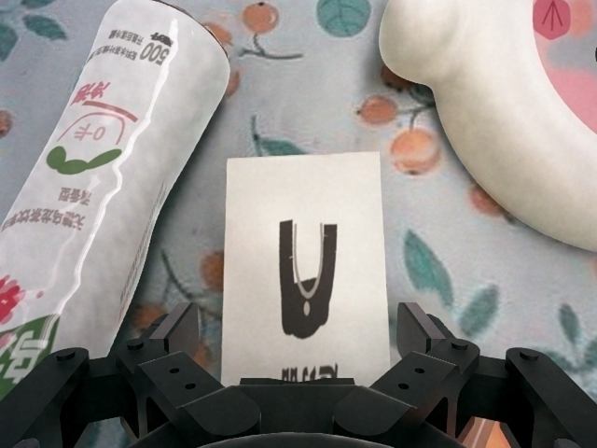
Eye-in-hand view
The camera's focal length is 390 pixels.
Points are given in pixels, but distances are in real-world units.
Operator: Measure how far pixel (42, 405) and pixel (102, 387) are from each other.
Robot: About 23 mm
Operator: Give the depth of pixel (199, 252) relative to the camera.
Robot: About 208 mm
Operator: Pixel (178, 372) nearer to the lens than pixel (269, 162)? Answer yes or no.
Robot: Yes
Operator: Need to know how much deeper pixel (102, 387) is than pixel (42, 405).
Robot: About 22 mm
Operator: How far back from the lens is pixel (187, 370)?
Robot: About 99 mm
